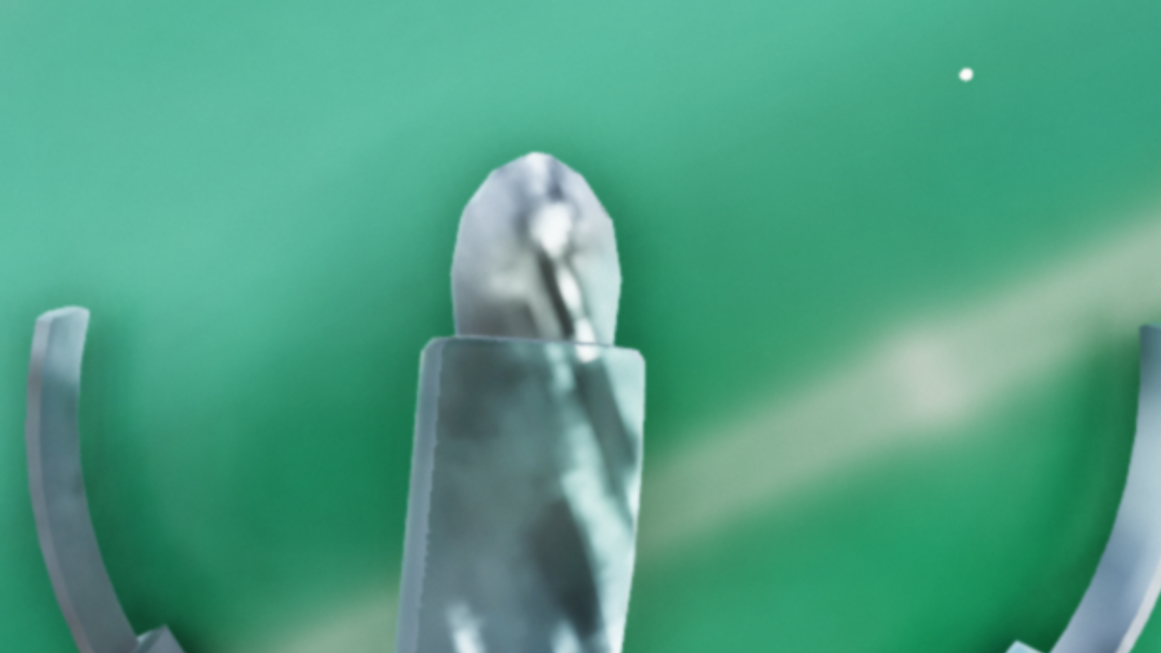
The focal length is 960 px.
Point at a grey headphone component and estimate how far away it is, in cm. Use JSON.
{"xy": [505, 530], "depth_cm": 11.5}
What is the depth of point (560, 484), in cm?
11.5
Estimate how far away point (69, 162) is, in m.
0.140
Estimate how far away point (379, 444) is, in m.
0.154
